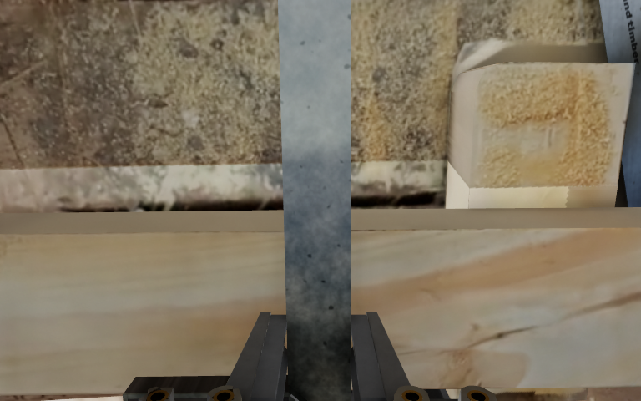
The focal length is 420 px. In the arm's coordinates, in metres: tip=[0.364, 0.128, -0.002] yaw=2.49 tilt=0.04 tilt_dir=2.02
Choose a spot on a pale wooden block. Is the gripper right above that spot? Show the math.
Pale wooden block: at (517, 121)
Where the gripper would land: (316, 290)
Offset right in the picture ≈ 0.127 m
Offset up in the picture ≈ 0.091 m
Picture right, in the arm's axes = (cos(yaw), sin(yaw)) = (cos(2.49), sin(2.49)) = (-0.795, 0.606)
Picture up, in the arm's axes = (-sin(yaw), cos(yaw)) = (-0.606, -0.795)
Move = offset right × picture right + offset up × picture up = 0.127 × (-0.795, 0.606) + 0.091 × (-0.606, -0.795) = (-0.156, 0.005) m
Target = tip + move = (0.364, 0.128) + (-0.156, 0.005) = (0.208, 0.133) m
Distance to move = √((-0.156)² + 0.005²) = 0.156 m
Lined up (within 0.02 m)? 0.156 ≥ 0.02, so no
